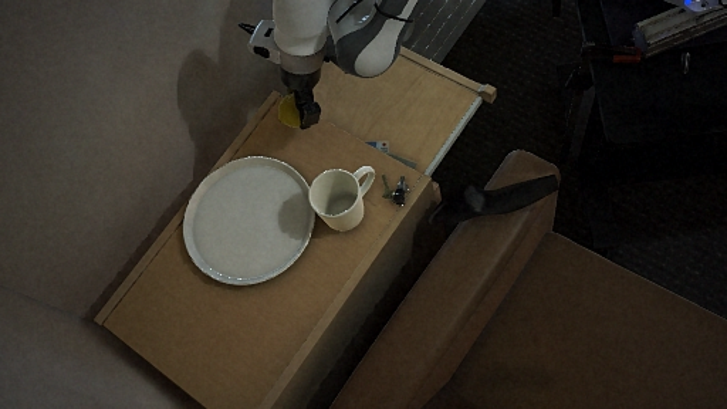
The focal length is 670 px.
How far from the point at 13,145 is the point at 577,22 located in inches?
69.42

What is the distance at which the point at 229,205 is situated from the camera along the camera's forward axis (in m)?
1.323

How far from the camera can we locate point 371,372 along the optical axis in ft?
3.939

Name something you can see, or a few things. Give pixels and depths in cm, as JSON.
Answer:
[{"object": "white plate", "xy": [242, 226], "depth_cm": 130.0}, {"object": "white mug", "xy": [332, 202], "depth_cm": 128.8}]

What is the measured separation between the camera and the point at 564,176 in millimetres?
2011

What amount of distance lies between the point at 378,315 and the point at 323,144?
0.393 m

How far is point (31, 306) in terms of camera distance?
3.957ft

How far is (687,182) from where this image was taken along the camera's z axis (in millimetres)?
1939

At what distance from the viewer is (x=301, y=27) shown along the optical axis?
3.461ft

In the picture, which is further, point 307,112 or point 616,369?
point 616,369

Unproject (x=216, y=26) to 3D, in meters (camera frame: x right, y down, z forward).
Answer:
(-0.288, -0.350, 1.324)

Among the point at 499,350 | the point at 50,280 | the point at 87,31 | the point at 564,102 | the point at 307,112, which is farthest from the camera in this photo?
the point at 564,102

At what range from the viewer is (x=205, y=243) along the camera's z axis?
4.265ft

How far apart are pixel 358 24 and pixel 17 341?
0.665 metres

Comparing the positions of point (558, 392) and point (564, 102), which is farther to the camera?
point (564, 102)

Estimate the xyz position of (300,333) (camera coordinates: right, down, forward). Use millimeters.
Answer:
(-113, 230, 1209)

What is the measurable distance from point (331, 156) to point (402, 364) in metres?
0.423

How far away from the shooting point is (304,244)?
1.250m
